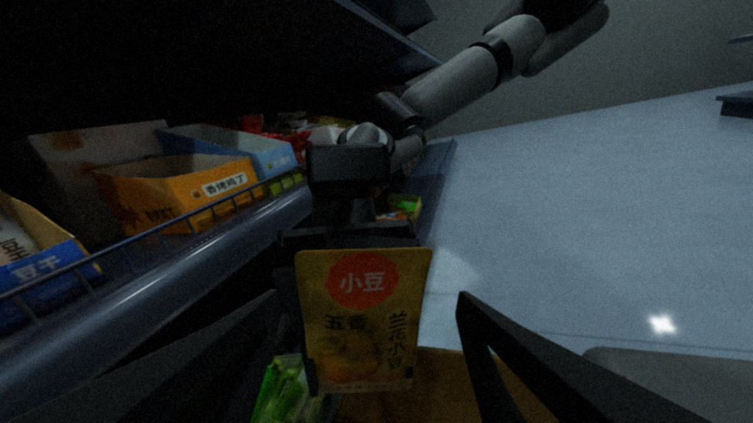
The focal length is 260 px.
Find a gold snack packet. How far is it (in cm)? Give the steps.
Location: (368, 307)
Edge pixels: (303, 322), (419, 319)
Size in the image = √((419 − 303)² + (322 − 319)²) = 116 px
True size ≈ 6.4 cm
Depth = focal length × true size / size in the image = 260 × 6.4 / 116 = 14.3 cm
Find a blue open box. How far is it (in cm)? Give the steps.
Location: (283, 158)
Edge pixels: (156, 134), (294, 166)
Size in the image = √((294 − 156)² + (166 − 134)²) = 142 px
True size ≈ 22.9 cm
Depth = focal length × true size / size in the image = 260 × 22.9 / 142 = 41.9 cm
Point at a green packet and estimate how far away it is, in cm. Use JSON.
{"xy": [268, 406], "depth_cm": 42.6}
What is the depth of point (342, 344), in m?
0.15
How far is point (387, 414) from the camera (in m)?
0.33
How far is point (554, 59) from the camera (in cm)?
33.2
